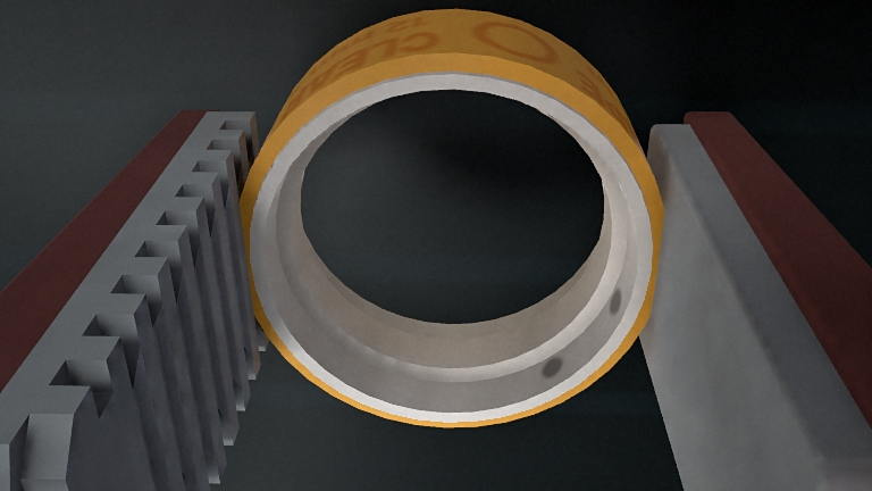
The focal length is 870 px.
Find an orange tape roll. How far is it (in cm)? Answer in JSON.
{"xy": [459, 44], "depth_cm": 6.3}
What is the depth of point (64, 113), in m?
0.101
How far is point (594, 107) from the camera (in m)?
0.063
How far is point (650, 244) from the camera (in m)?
0.067
